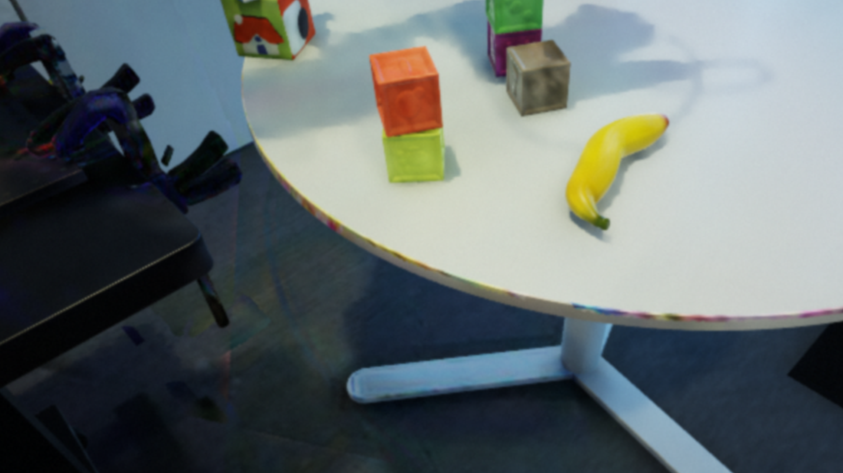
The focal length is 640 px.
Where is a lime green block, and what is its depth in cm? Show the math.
Pixel: (420, 150)
Endpoints: (384, 155), (444, 155)
Size in pixels = 444 - 384 = 60 px
Actual size ~ 5.6 cm
Distance = focal length * actual size / size in pixels = 640 * 5.6 / 60 = 59.7 cm
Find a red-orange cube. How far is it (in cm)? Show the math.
Pixel: (396, 72)
Endpoints: (401, 50), (414, 132)
Size in pixels = sqrt((414 - 401)**2 + (132 - 50)**2) = 83 px
Actual size ~ 7.4 cm
Distance = focal length * actual size / size in pixels = 640 * 7.4 / 83 = 57.1 cm
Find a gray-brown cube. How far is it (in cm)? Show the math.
Pixel: (545, 92)
Endpoints: (538, 41), (538, 113)
Size in pixels = 113 - 41 = 72 px
Actual size ~ 7.7 cm
Distance = focal length * actual size / size in pixels = 640 * 7.7 / 72 = 68.4 cm
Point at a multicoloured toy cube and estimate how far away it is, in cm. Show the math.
Pixel: (284, 13)
Endpoints: (229, 26), (313, 22)
Size in pixels = sqrt((313 - 229)**2 + (26 - 22)**2) = 84 px
Actual size ~ 10.5 cm
Distance = focal length * actual size / size in pixels = 640 * 10.5 / 84 = 80.0 cm
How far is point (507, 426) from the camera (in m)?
1.281
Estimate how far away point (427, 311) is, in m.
1.496
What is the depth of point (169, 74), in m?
1.706
